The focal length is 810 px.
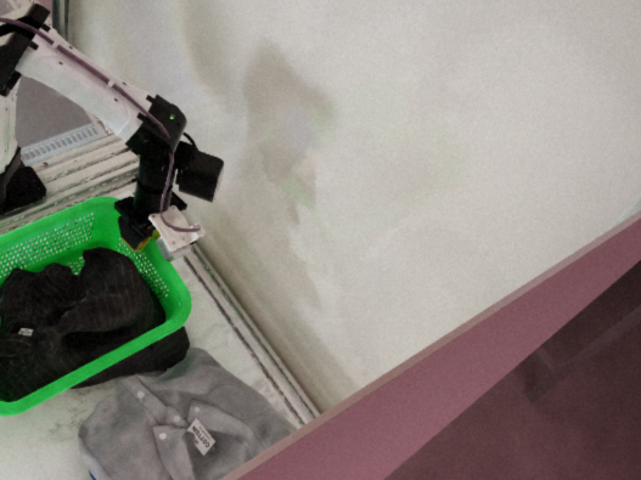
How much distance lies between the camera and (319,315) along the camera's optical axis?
4.293ft

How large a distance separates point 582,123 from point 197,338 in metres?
0.827

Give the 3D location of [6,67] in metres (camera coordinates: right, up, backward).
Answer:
(-0.423, 0.233, -1.084)

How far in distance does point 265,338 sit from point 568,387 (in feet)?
4.543

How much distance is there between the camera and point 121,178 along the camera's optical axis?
1.571 meters

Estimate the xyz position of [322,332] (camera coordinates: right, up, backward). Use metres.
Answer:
(0.004, -0.151, -1.322)

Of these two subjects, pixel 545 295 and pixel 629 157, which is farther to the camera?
pixel 629 157

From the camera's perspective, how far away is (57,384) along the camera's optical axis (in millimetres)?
1167

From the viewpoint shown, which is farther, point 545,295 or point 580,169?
point 580,169

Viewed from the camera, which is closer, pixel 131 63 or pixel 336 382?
pixel 336 382

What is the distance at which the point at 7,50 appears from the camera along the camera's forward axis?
105.9 centimetres

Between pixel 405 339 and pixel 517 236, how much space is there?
30.0cm

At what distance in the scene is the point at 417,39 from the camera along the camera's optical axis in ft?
2.952

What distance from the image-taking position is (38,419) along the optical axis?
49.28 inches

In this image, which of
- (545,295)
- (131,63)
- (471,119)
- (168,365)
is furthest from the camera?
(131,63)

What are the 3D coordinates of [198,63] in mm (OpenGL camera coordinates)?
(-193, 278, -1288)

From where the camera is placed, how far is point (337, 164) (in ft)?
3.628

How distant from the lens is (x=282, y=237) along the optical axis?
4.265 feet

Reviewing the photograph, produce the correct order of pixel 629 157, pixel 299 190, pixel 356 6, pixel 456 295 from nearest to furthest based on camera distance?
pixel 629 157, pixel 356 6, pixel 456 295, pixel 299 190

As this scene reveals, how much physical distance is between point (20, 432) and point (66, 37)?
817 millimetres

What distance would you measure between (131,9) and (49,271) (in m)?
0.471

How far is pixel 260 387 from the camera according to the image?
139.0 centimetres

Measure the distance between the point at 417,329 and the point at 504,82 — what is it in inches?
15.79
